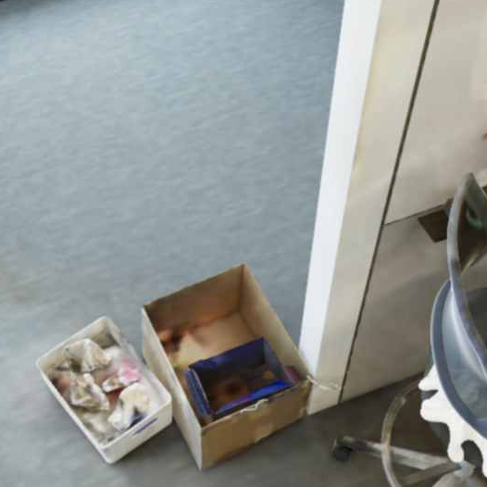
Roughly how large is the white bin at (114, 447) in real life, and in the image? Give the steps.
True size ≈ 40.7 cm
Opposite edges: (68, 339), (147, 439)
Size in pixels = √((147 - 68)² + (439 - 339)²) = 127 px
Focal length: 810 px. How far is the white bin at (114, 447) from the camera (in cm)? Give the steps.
Distance from the camera = focal length × true size / size in pixels = 810 × 40.7 / 127 = 259.6 cm
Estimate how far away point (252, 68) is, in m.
3.415
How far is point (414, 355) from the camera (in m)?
2.465
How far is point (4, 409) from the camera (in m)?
2.632
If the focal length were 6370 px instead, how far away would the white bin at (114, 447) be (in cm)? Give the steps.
Distance from the camera = focal length × true size / size in pixels = 6370 × 40.7 / 127 = 2041.4 cm
